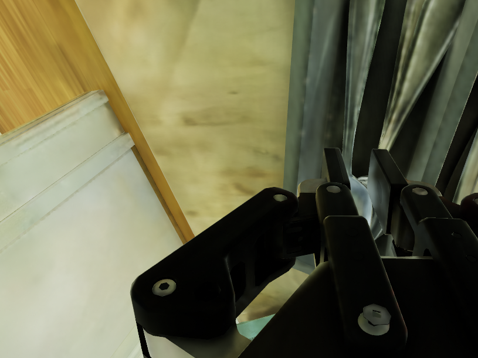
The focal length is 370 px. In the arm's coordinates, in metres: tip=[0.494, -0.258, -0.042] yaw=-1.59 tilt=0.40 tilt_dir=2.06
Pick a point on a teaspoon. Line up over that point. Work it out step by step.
Teaspoon: pixel (372, 4)
Where the gripper would land: (372, 118)
Offset right in the picture ≈ -0.008 m
Offset up in the picture ≈ 0.061 m
Picture right, in the arm's axes = (cos(yaw), sin(yaw)) = (cos(-1.59), sin(-1.59)) = (-0.019, -1.000)
Picture up, in the arm's axes = (-sin(yaw), cos(yaw)) = (1.000, -0.019)
Move = offset right * picture right + offset up * picture up = -0.008 * (-0.019, -1.000) + 0.061 * (1.000, -0.019) = (0.061, 0.007) m
New position = tip + move = (0.494, -0.258) + (0.061, 0.007) = (0.555, -0.251) m
Distance to move = sqrt(0.061^2 + 0.007^2) = 0.061 m
Already lined up (within 0.02 m)? 0.061 >= 0.02, so no
